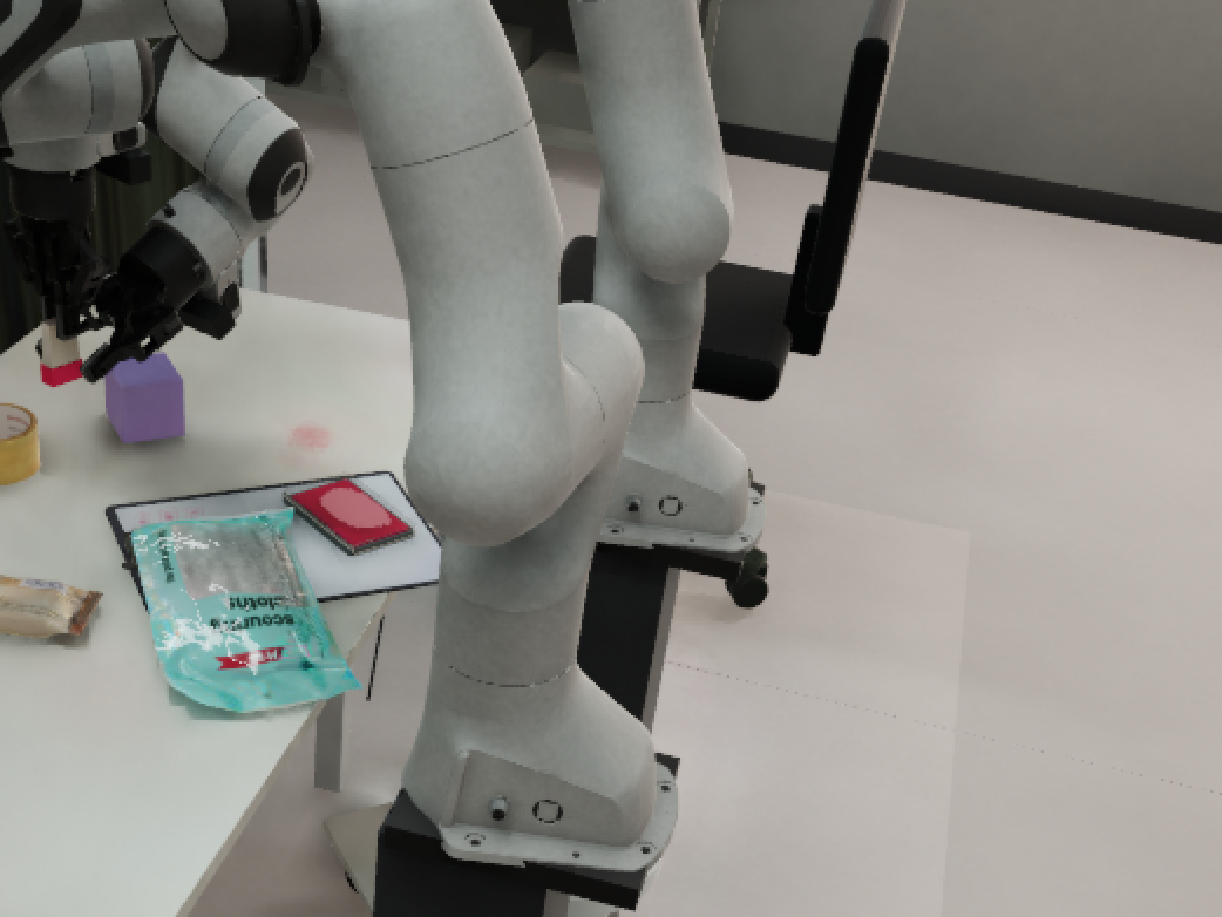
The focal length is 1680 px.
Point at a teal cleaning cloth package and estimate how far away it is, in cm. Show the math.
Position in the image: (235, 629)
Edges: (152, 630), (313, 595)
Apparent size = √((313 − 152)² + (630 − 595)²) = 165 px
Physical size ≈ 15.5 cm
Distance = focal length × physical size / apparent size = 1680 × 15.5 / 165 = 157.8 cm
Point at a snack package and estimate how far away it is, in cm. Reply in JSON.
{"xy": [8, 610], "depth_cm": 146.4}
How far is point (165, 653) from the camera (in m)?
1.462
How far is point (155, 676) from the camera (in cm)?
145.6
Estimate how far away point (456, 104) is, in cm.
102.5
